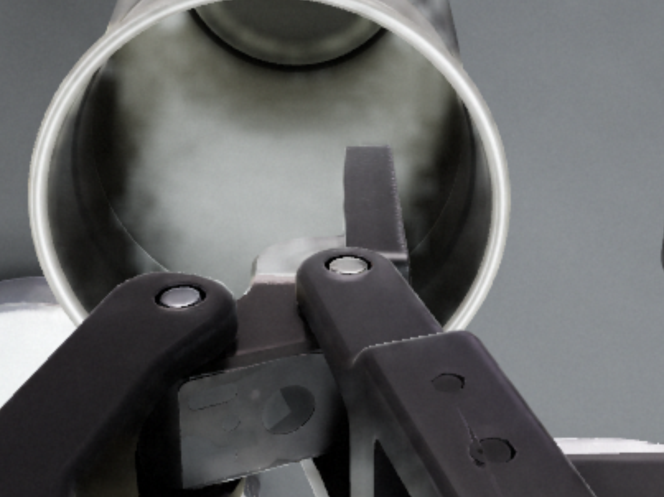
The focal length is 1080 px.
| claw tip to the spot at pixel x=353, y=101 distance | 20 centimeters |
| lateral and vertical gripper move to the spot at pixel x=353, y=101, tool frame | Left: 2 centimeters, down: 5 centimeters |
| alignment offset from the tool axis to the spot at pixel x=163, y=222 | Left: 7 centimeters, down: 4 centimeters |
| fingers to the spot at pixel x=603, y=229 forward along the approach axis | 24 centimeters |
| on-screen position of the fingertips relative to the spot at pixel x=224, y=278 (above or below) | Above |
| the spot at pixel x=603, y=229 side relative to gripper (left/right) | Right |
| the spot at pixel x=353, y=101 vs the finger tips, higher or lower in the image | Higher |
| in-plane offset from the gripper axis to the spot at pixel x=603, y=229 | Right: 9 centimeters, down: 13 centimeters |
